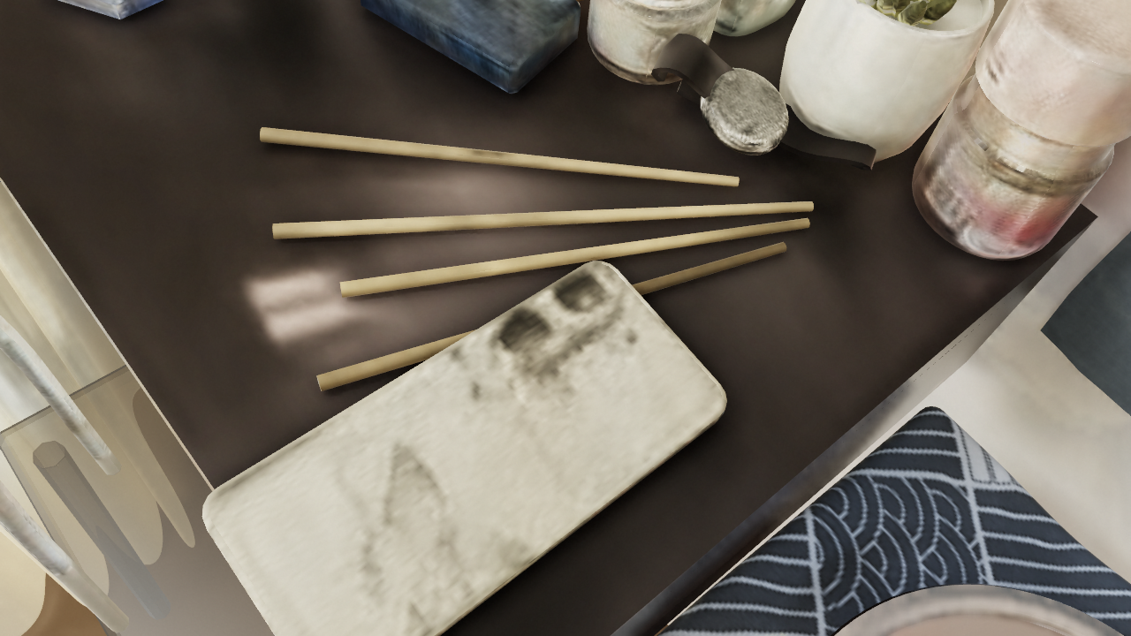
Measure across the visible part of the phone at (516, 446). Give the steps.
True span ≈ 16.6 cm
Edges: (255, 605), (684, 344)
Span in pixels = √((684 - 255)² + (605 - 344)²) = 502 px
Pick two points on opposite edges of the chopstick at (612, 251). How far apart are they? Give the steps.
True span ≈ 19.0 cm
Edges: (341, 290), (810, 223)
Span in pixels = √((810 - 341)² + (290 - 223)²) = 474 px
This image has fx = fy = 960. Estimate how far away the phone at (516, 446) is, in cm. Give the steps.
Depth = focal length · true span / span in pixels = 960 · 16.6 / 502 = 31.7 cm
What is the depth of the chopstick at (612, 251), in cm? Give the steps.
Depth = focal length · true span / span in pixels = 960 · 19.0 / 474 = 38.5 cm
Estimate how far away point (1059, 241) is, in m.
0.408
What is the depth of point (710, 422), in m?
0.333
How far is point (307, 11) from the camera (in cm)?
43.8
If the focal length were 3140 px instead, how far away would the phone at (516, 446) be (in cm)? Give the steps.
Depth = focal length · true span / span in pixels = 3140 · 16.6 / 502 = 103.8 cm
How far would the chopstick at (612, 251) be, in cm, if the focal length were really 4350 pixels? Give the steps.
Depth = focal length · true span / span in pixels = 4350 · 19.0 / 474 = 174.4 cm
